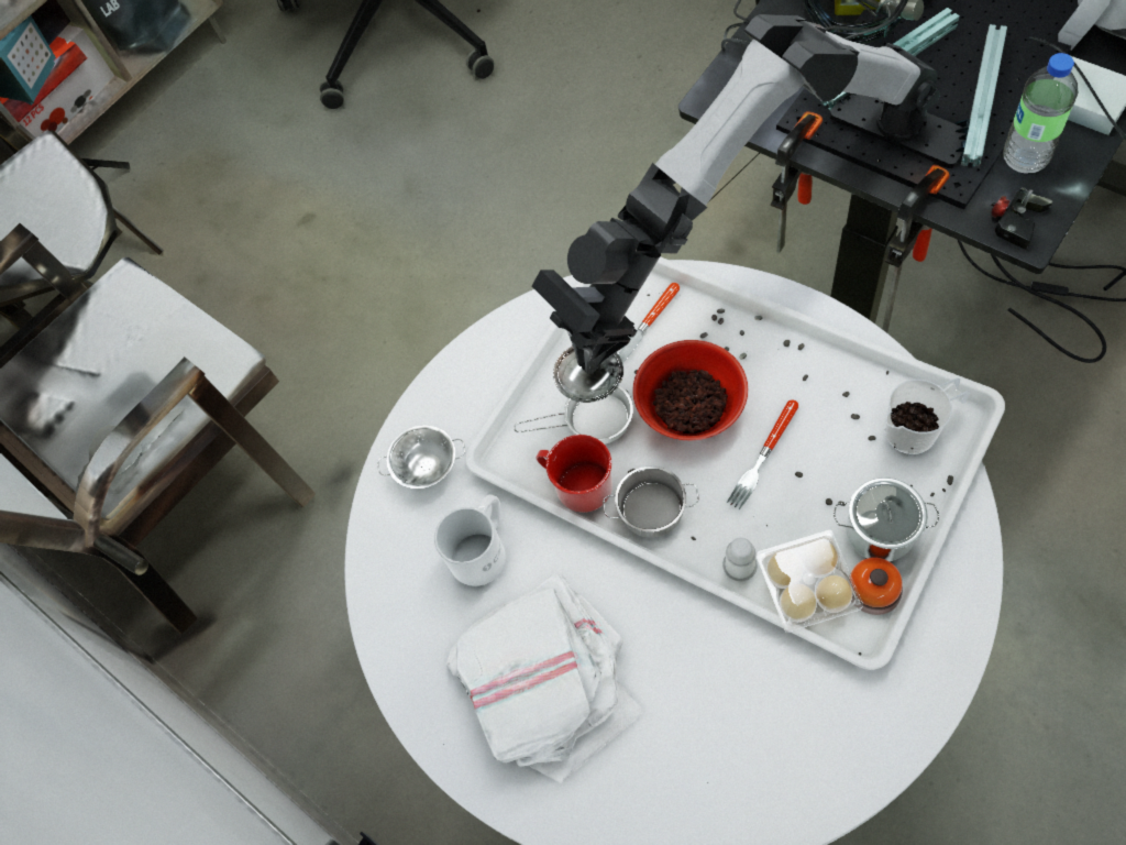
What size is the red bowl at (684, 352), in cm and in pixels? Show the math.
Actual span ≈ 16.5 cm
Edges: (632, 390), (748, 390)
Apparent span = 748 − 632 = 116 px
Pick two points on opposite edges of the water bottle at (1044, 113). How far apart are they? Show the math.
Actual span ≈ 6.4 cm
Edges: (1019, 103), (1065, 122)
Apparent span = √((1065 − 1019)² + (122 − 103)²) = 50 px
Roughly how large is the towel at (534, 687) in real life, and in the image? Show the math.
Actual span ≈ 20.5 cm
Edges: (500, 611), (567, 759)
Apparent span = √((567 − 500)² + (759 − 611)²) = 162 px
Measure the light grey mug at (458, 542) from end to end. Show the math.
Actual span ≈ 8.5 cm
Edges: (435, 545), (499, 539)
Apparent span = √((499 − 435)² + (545 − 539)²) = 64 px
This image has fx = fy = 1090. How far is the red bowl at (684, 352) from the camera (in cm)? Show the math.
Depth = focal length × actual span / apparent span = 1090 × 16.5 / 116 = 155.0 cm
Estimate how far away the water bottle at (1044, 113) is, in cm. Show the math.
Depth = focal length × actual span / apparent span = 1090 × 6.4 / 50 = 139.5 cm
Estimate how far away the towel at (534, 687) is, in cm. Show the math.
Depth = focal length × actual span / apparent span = 1090 × 20.5 / 162 = 137.9 cm
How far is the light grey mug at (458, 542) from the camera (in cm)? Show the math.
Depth = focal length × actual span / apparent span = 1090 × 8.5 / 64 = 144.8 cm
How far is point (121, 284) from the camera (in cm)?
225.4
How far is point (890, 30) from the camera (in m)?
1.685
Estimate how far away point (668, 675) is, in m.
1.433
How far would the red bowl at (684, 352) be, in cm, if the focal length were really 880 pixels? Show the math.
Depth = focal length × actual span / apparent span = 880 × 16.5 / 116 = 125.2 cm
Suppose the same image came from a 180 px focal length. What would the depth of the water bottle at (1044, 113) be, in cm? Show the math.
Depth = focal length × actual span / apparent span = 180 × 6.4 / 50 = 23.0 cm
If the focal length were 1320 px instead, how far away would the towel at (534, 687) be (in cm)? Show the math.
Depth = focal length × actual span / apparent span = 1320 × 20.5 / 162 = 167.0 cm
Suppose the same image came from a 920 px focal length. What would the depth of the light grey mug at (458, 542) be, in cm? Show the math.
Depth = focal length × actual span / apparent span = 920 × 8.5 / 64 = 122.2 cm
